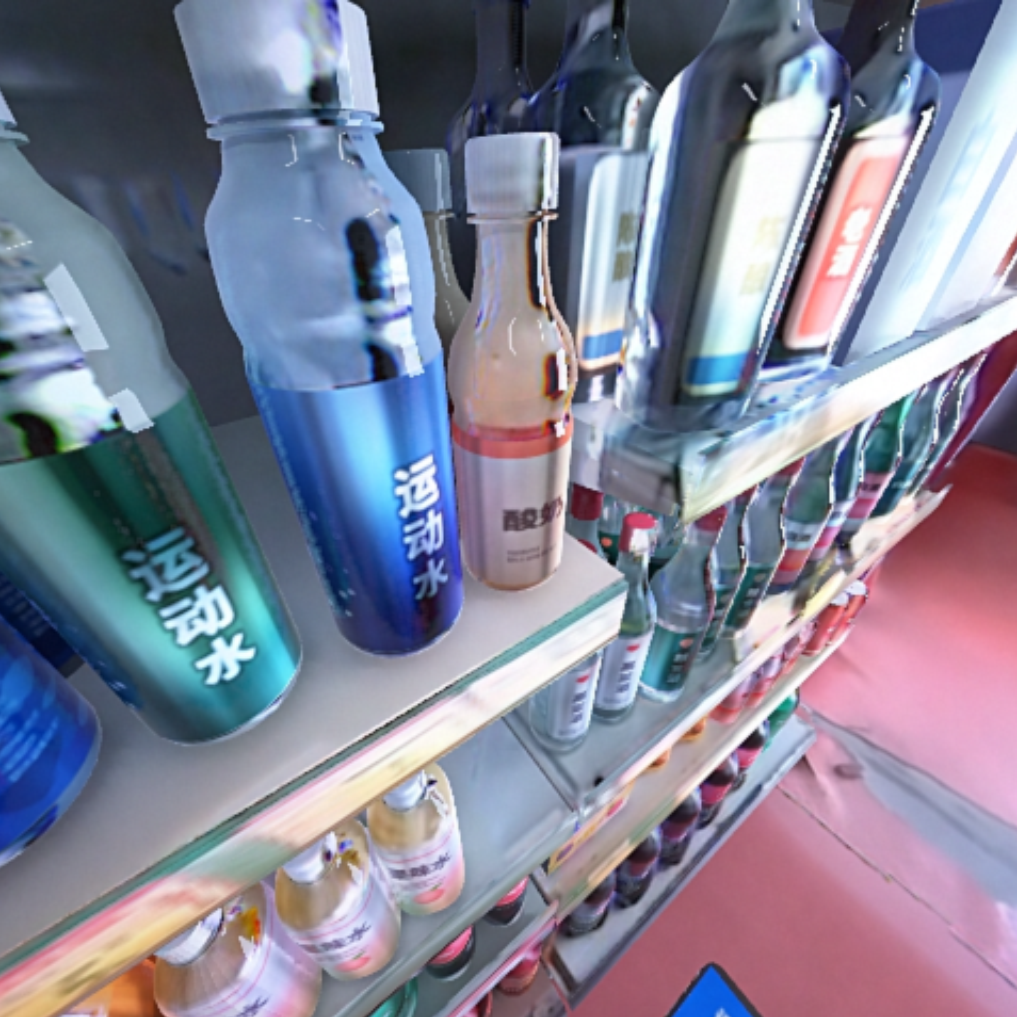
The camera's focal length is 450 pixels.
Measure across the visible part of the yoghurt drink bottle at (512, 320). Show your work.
Real span ~ 17.9 cm
Edge pixels: (512, 134), (512, 592)
Span in the image = 592 - 134 = 458 px
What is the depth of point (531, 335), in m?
0.164
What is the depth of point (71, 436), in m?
0.104
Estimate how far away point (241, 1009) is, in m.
0.260
